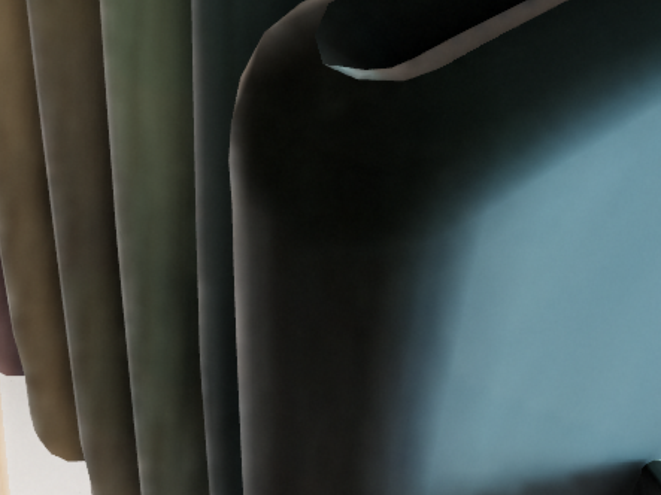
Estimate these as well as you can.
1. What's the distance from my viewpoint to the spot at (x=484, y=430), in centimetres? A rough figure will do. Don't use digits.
nine centimetres
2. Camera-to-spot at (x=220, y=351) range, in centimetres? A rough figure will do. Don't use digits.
twelve centimetres
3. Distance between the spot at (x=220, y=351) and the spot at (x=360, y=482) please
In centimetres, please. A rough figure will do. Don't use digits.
four centimetres
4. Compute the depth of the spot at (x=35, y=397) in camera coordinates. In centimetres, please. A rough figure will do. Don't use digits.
seventeen centimetres
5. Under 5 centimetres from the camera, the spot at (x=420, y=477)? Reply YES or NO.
NO
